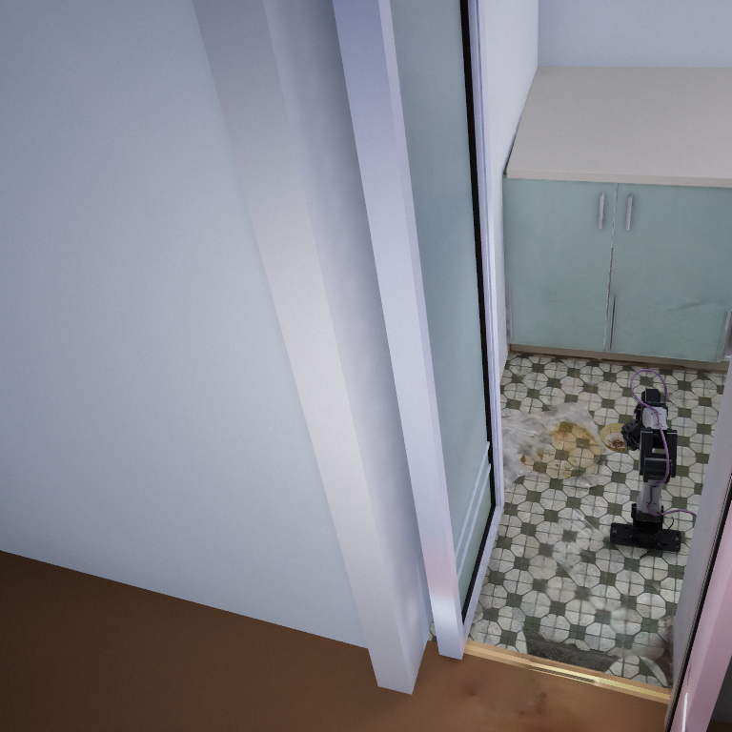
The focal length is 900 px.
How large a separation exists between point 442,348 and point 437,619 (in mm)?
849

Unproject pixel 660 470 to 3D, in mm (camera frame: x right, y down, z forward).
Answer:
(768, 273, 2346)

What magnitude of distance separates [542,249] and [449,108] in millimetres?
1286

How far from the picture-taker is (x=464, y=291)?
197.5cm

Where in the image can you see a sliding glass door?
(394,63)

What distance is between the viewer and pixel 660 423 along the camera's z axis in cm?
239.7

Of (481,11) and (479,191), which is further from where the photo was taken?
(479,191)

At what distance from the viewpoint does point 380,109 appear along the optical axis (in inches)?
49.88

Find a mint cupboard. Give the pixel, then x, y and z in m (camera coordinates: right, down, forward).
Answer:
(673,268), at (0.952, -0.302, 2.781)

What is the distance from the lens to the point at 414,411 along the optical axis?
5.705 feet

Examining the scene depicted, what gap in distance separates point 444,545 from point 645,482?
2.213 ft

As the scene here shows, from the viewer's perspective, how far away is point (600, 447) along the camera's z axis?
292.9cm

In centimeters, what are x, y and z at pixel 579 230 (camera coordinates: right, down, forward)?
(66.0, -41.9, 277.0)

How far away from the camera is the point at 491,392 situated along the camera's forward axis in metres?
2.36

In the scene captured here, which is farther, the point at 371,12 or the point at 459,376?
the point at 459,376

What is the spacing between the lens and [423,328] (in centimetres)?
159.0

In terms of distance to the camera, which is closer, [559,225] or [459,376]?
[459,376]

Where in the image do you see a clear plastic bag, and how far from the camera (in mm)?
(538, 437), 2990 mm

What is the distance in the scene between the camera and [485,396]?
237.4 centimetres

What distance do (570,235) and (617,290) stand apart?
10.20 inches
